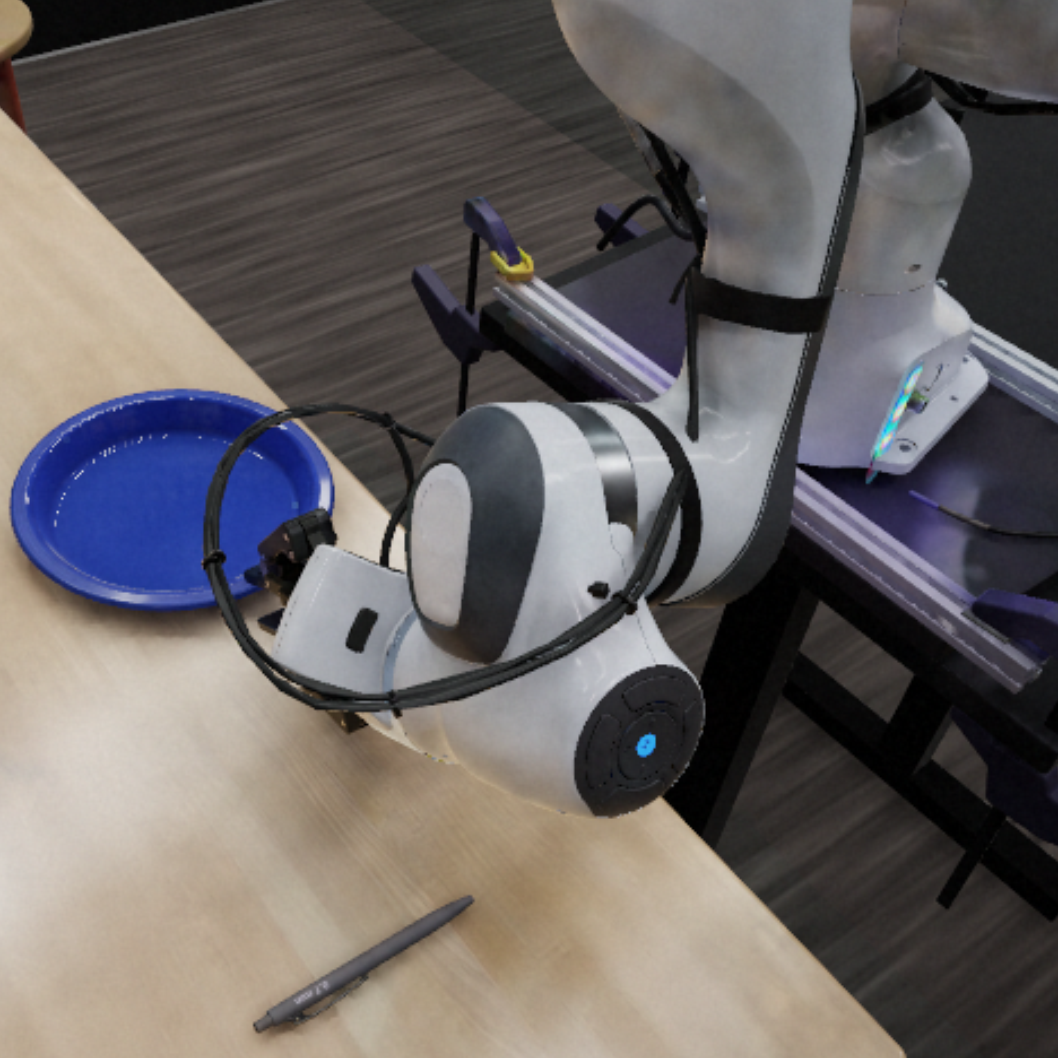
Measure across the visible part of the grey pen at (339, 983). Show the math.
Real span ≈ 13.2 cm
Edges: (258, 1033), (469, 906)
Apparent span = sqrt((469 - 258)^2 + (1033 - 906)^2) = 246 px
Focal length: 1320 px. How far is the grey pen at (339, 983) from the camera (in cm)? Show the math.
Depth = focal length * real span / apparent span = 1320 * 13.2 / 246 = 70.8 cm
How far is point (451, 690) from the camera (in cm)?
48.2
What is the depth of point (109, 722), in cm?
80.5
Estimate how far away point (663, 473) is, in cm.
57.0
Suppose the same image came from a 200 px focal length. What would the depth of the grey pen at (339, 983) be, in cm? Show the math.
Depth = focal length * real span / apparent span = 200 * 13.2 / 246 = 10.7 cm
